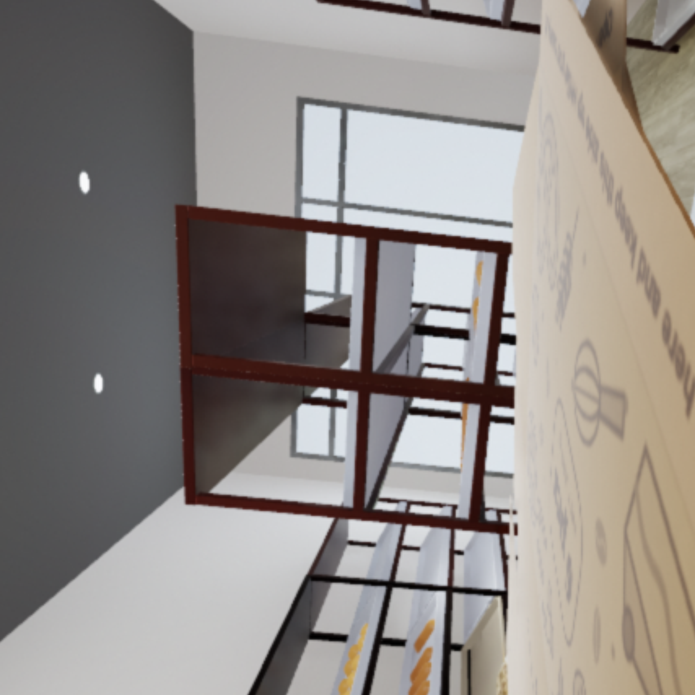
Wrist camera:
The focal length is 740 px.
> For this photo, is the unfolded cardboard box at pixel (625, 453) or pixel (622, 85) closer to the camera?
The unfolded cardboard box at pixel (625, 453) is nearer.
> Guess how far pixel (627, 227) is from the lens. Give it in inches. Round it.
Estimated at 3 in.
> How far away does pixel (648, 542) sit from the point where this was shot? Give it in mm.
Its depth is about 71 mm.
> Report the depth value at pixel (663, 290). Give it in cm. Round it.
I'd say 7 cm.
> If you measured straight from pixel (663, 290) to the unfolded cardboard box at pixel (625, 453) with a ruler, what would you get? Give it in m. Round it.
Approximately 0.02 m.
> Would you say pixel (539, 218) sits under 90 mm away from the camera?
no
